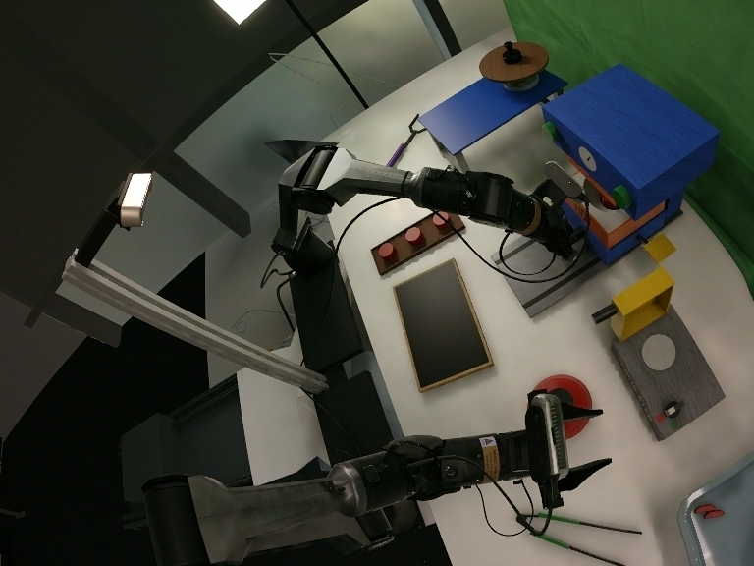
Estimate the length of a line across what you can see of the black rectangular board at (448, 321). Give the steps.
True size: about 13.9 cm
Endpoints: (405, 337), (475, 312)
Size in the image = sqrt((475 - 405)^2 + (337 - 312)^2) = 74 px
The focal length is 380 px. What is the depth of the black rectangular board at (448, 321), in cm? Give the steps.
Distance = focal length * true size / size in the image = 380 * 13.9 / 74 = 71.4 cm
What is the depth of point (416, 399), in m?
0.662
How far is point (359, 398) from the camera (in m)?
0.697
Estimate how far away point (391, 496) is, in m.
0.329
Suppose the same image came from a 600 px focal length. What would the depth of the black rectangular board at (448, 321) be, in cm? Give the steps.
Distance = focal length * true size / size in the image = 600 * 13.9 / 74 = 112.7 cm
